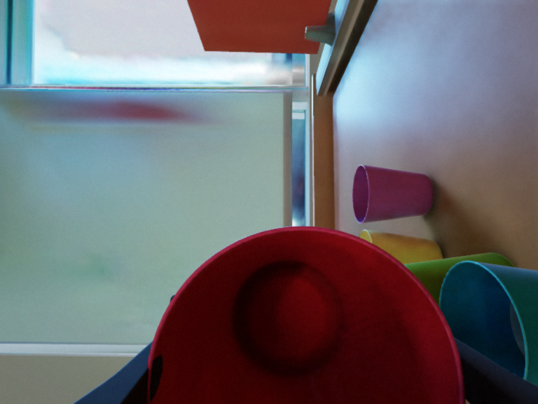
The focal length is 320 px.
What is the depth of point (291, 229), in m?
0.084
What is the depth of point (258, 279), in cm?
16.6
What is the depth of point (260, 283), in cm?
16.5
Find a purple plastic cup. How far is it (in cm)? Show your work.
Pixel: (384, 193)
Edges: (352, 194), (433, 194)
Apparent span = 433 - 352 = 81 px
True span: about 10.7 cm
Distance = focal length * true span / apparent span = 320 * 10.7 / 81 = 42.3 cm
